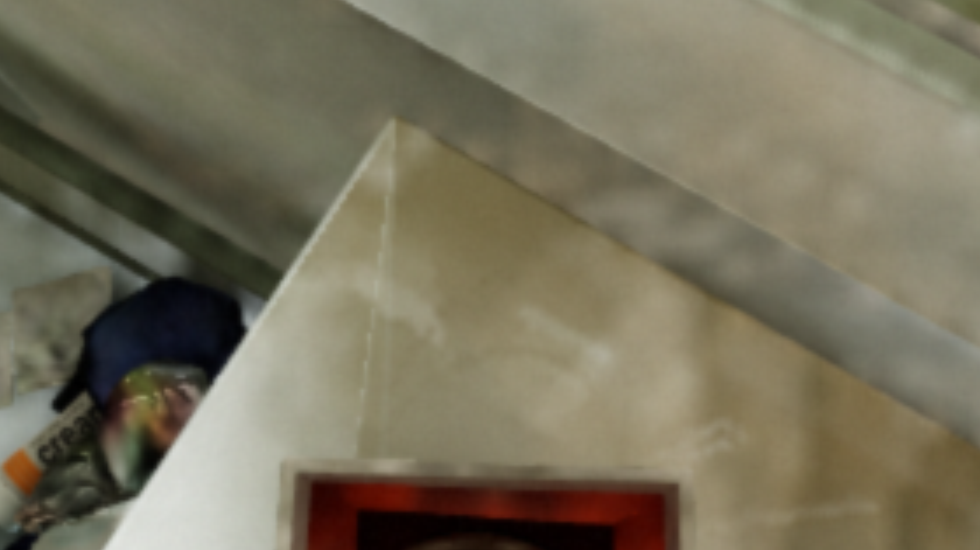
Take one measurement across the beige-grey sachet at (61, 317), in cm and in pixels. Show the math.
Physical size ≈ 6.1 cm
Edge pixels: (60, 277), (65, 384)
Apparent size = √((65 - 60)² + (384 - 277)²) = 107 px
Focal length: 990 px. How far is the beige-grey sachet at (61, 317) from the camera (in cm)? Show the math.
Distance from the camera = focal length · physical size / apparent size = 990 · 6.1 / 107 = 56.4 cm
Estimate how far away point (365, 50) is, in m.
0.26
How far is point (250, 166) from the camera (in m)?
0.45
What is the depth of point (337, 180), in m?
0.38
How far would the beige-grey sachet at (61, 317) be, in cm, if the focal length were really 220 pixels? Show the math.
Distance from the camera = focal length · physical size / apparent size = 220 · 6.1 / 107 = 12.5 cm
